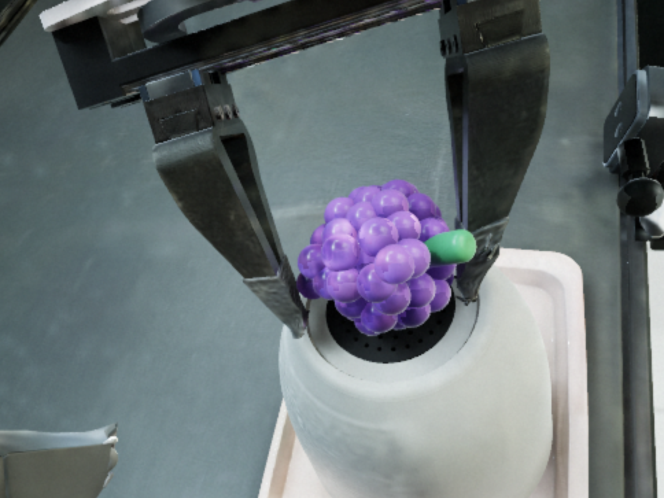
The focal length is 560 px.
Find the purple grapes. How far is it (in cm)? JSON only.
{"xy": [376, 233], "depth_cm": 16.4}
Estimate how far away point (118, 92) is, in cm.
16.7
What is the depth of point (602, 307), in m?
0.301
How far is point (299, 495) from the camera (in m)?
0.297
